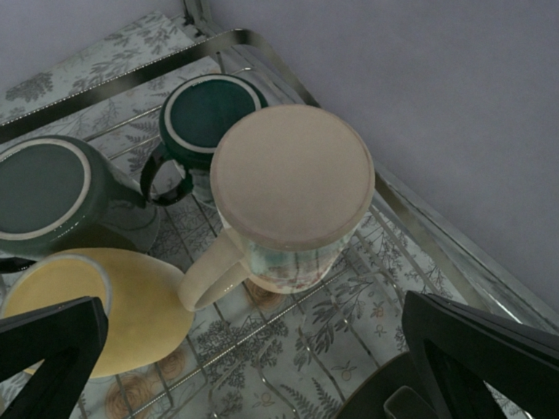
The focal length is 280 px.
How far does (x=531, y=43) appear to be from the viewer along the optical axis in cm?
17.4

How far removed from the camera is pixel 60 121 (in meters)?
0.327

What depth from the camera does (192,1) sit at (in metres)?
0.395

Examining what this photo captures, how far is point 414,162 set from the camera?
31.3cm

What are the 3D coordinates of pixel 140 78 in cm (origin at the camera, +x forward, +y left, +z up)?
(21.7, 10.9, 10.3)

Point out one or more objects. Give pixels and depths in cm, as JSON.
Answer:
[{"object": "metal wire dish rack", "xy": [132, 81], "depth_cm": 21.5}, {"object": "beige cup", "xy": [277, 195], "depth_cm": 12.0}]

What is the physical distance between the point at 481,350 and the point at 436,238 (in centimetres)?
29.8

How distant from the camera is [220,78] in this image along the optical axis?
20.9 centimetres

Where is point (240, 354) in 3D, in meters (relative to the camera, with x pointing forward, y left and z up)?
(0.220, 0.031, -0.116)

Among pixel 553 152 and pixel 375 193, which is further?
pixel 375 193

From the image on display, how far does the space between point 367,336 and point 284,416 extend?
0.099 m

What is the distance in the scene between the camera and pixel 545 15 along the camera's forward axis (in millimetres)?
162

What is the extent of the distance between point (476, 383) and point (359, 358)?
0.206 meters

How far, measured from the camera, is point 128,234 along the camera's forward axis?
0.212 metres

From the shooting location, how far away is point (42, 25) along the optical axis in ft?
1.053

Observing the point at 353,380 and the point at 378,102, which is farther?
the point at 378,102

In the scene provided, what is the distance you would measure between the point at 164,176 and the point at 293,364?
0.233m

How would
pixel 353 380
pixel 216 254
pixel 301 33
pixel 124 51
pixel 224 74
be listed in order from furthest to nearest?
pixel 124 51 > pixel 301 33 > pixel 353 380 > pixel 224 74 > pixel 216 254
